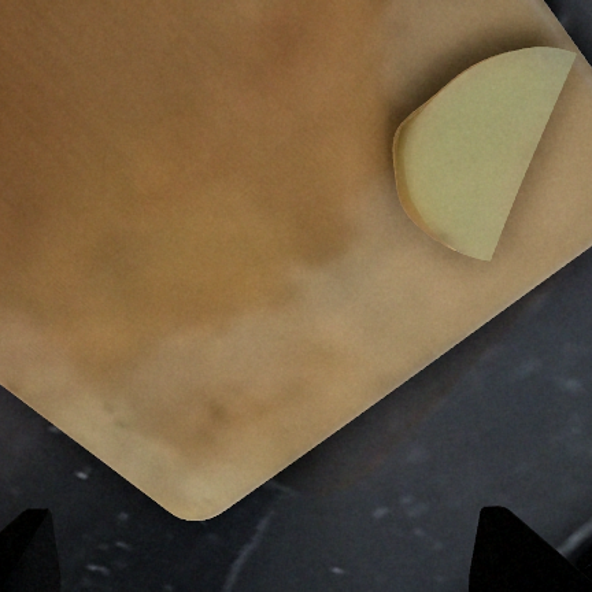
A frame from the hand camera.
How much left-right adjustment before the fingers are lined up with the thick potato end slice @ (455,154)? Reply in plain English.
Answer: Centering the tool tip on the thick potato end slice @ (455,154) calls for a sideways translation of 4.2 centimeters to the right.
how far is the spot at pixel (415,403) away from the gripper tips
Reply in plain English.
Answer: From the end effector fingertips to the spot at pixel (415,403) it is 14.4 centimeters.
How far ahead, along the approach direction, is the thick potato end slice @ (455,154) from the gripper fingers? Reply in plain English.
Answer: In the pointing direction, the distance still to close between the jaws and the thick potato end slice @ (455,154) is 9.9 centimeters.
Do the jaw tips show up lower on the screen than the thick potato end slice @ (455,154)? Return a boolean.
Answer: True.
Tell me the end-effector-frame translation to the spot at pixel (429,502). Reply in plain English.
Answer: Measured from the fingertips in the end effector's frame, the spot at pixel (429,502) lies 4.9 centimeters to the right, 10.5 centimeters down and 11.9 centimeters forward.
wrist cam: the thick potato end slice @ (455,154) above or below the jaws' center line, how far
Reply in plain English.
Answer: According to the wrist camera, the thick potato end slice @ (455,154) sits relative to the claw's center line at 1.4 centimeters up.
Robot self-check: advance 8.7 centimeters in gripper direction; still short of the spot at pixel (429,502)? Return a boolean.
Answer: True
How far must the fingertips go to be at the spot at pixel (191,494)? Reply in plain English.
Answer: From the end effector fingertips to the spot at pixel (191,494) it is 14.3 centimeters.
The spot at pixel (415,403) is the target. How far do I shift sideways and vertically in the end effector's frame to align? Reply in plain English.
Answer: Aligning the claw with the spot at pixel (415,403) in the tool frame takes 4.2 centimeters to the right and 6.8 centimeters down.
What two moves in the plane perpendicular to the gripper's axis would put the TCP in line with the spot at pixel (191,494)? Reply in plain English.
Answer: The in-plane displacement from the gripper axis to the spot at pixel (191,494) amounts to 2.2 centimeters to the left and 9.0 centimeters down.
